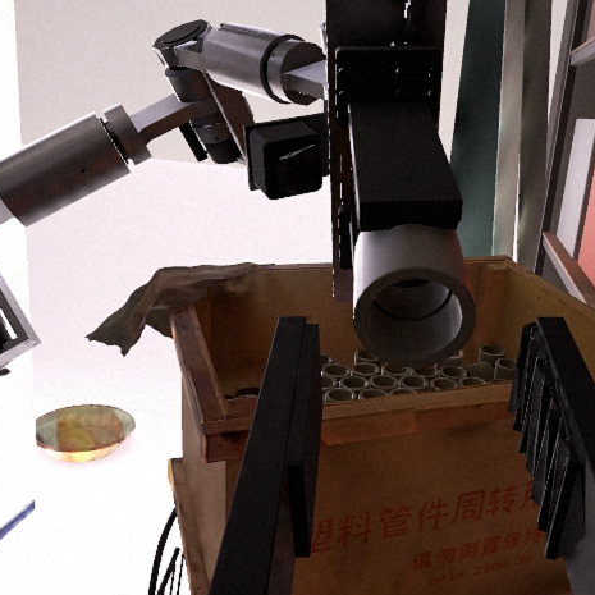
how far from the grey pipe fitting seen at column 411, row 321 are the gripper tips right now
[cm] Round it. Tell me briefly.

3 cm from the fingertips.

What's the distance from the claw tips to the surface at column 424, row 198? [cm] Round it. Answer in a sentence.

The surface at column 424, row 198 is 5 cm away.

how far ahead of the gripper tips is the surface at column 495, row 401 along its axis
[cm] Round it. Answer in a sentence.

It's 25 cm.

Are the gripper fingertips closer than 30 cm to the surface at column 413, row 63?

yes

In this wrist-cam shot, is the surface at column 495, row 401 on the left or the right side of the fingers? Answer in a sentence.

The answer is right.

